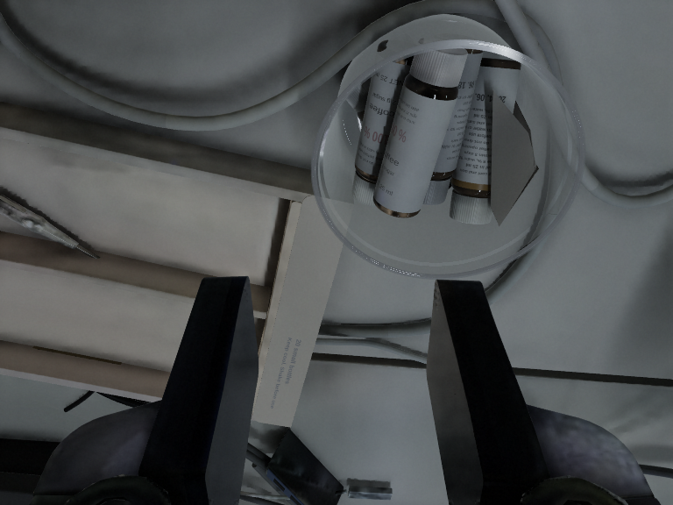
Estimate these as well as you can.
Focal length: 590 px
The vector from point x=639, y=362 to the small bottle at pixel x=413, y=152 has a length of 284 mm.
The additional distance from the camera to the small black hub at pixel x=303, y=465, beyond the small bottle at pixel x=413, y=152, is 249 mm.
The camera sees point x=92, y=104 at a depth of 301 mm.
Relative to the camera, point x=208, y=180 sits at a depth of 318 mm.
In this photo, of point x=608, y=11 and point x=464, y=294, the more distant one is point x=608, y=11.
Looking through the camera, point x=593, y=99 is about 311 mm away.
